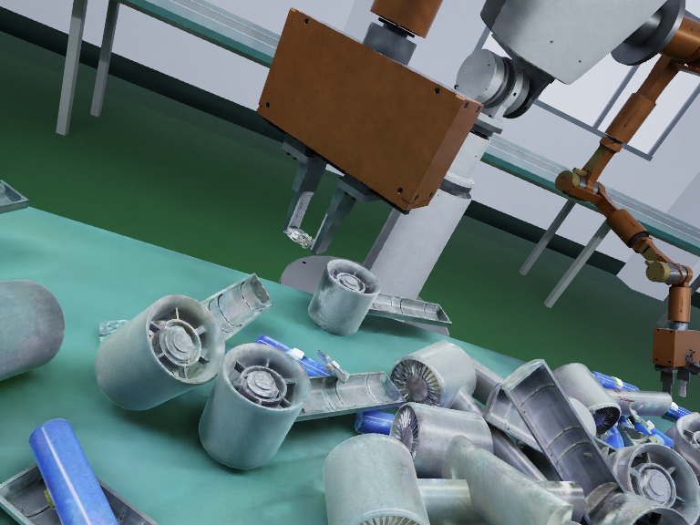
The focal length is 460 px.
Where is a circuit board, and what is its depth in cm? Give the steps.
Location: (296, 235)
Edges: (288, 228), (311, 246)
Size in pixels = √((311 - 288)² + (246 - 228)²) = 29 px
Physical size ≈ 2.6 cm
Depth = focal length · physical size / size in pixels = 460 · 2.6 / 29 = 41.2 cm
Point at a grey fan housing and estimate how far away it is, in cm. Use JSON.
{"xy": [340, 310], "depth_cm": 40.3}
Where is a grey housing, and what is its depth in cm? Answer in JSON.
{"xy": [265, 386], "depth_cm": 26.3}
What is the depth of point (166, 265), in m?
0.402
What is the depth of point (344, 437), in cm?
32.1
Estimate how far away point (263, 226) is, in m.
2.253
